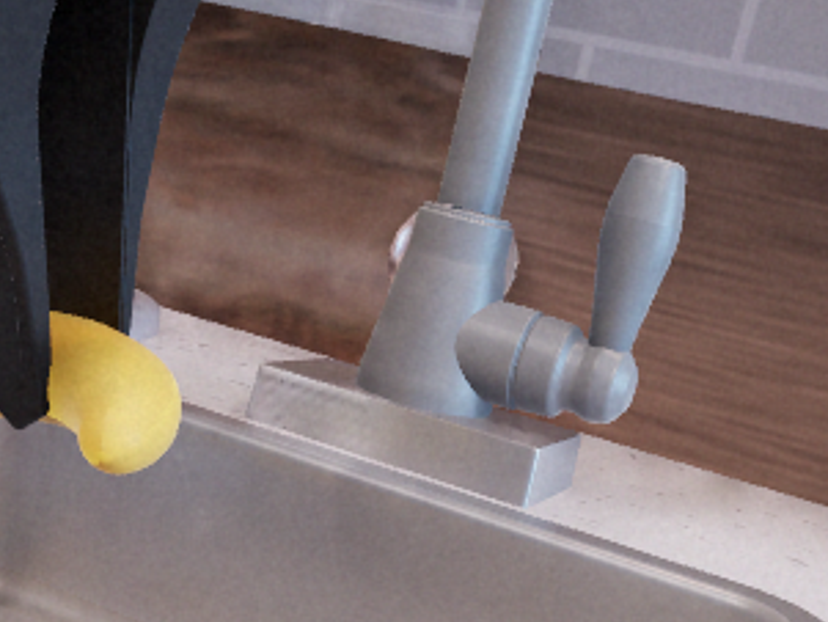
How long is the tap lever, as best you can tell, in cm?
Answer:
5.4 centimetres
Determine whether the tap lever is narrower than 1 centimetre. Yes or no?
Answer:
No
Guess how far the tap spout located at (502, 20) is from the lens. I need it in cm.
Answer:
34.0 centimetres
